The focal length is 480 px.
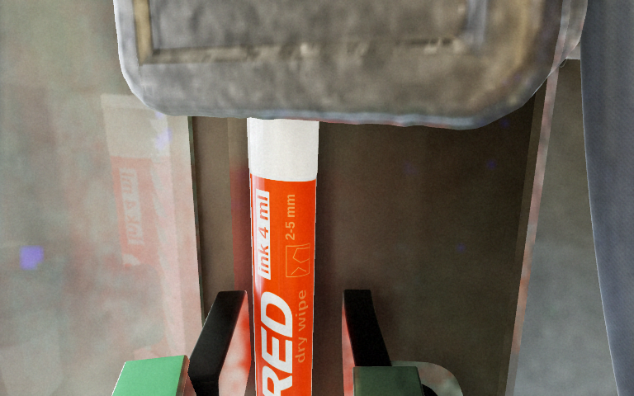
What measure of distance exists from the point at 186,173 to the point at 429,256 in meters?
0.062

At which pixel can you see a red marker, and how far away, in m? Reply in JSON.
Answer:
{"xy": [290, 266], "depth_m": 0.113}

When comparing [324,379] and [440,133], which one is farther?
[324,379]

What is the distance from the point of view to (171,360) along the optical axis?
75 millimetres

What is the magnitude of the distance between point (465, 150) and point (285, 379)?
0.071m

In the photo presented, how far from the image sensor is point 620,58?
21.9cm

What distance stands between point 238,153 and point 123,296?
42 mm

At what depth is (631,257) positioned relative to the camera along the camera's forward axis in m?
0.237

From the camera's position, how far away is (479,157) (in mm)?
103

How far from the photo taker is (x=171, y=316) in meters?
0.121

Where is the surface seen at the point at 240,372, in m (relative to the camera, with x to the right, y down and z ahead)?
(-0.017, 0.039, 0.109)

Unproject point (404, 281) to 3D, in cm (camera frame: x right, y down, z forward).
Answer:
(2.2, 2.1, 11.9)

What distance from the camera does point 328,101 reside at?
4.7cm

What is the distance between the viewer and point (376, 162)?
0.115m

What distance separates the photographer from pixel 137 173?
0.345 feet

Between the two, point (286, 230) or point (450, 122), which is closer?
point (450, 122)

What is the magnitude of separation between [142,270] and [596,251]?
0.799 feet

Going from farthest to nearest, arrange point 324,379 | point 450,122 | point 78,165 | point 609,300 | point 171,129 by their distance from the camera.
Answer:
point 609,300, point 324,379, point 171,129, point 78,165, point 450,122
